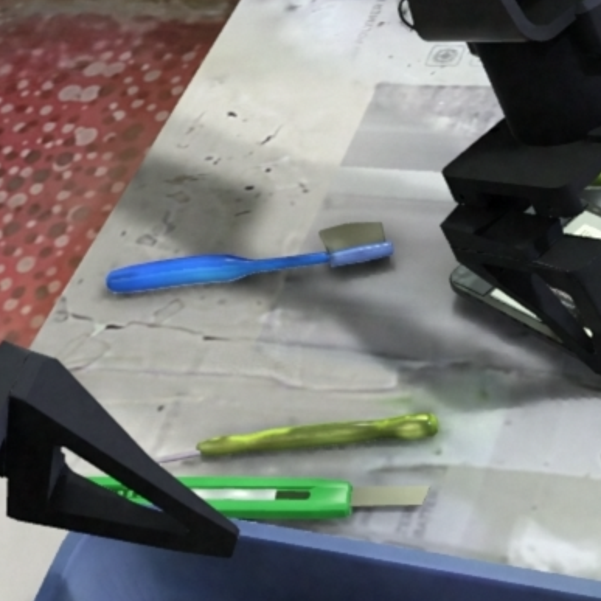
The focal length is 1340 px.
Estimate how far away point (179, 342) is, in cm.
62.3
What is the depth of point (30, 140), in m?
2.224
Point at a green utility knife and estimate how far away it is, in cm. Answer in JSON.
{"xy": [302, 499], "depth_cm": 53.2}
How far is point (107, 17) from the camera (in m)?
2.434
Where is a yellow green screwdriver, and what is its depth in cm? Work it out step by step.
Position in the image: (291, 437)
Edges: (195, 447), (437, 424)
Size in pixels = √((437 - 195)² + (447 - 424)²) = 243 px
Actual size ≈ 10.0 cm
Distance from the camera = focal length × actual size / size in pixels = 1340 × 10.0 / 243 = 55.1 cm
